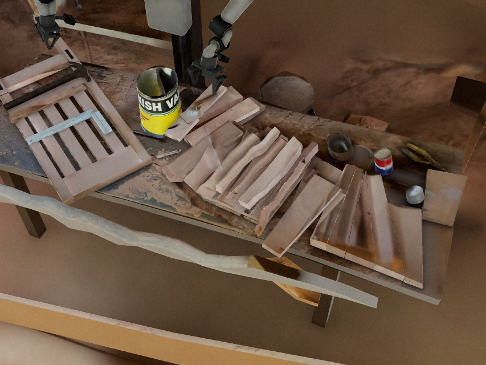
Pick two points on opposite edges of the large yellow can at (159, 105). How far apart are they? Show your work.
Actual size ≈ 26.3 cm
Opposite edges: (154, 66), (164, 137)
Apparent size = sqrt((164 - 154)^2 + (137 - 66)^2) = 72 px
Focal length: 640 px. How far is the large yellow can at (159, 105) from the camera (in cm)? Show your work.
Depth = focal length * actual size / apparent size = 640 * 26.3 / 72 = 233.8 cm
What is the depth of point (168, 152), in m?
2.356
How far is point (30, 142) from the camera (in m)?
2.388
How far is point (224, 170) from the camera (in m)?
2.219
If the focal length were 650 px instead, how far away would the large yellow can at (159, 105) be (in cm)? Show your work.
Depth = focal length * actual size / apparent size = 650 * 26.3 / 72 = 237.4 cm
